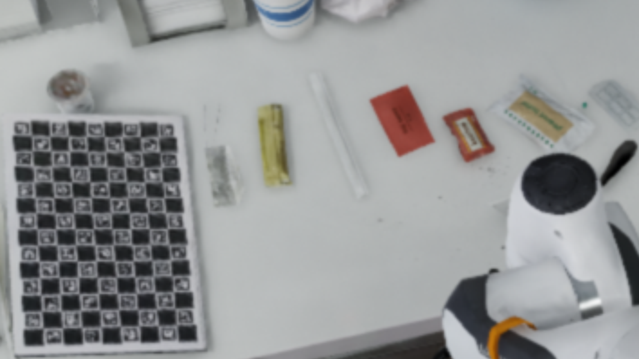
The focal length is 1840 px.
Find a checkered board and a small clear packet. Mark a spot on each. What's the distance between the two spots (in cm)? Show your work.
Checkered board: at (114, 204), depth: about 202.9 cm
Small clear packet: at (217, 156), depth: about 209.4 cm
Difference in the image plane: about 11.6 cm
Depth difference = 209.4 - 202.9 = 6.5 cm
Straight-line distance = sqrt(difference in the image plane^2 + depth difference^2) = sqrt(11.6^2 + 6.5^2) = 13.3 cm
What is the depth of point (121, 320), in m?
1.96
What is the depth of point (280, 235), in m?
2.05
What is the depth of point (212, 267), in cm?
202.9
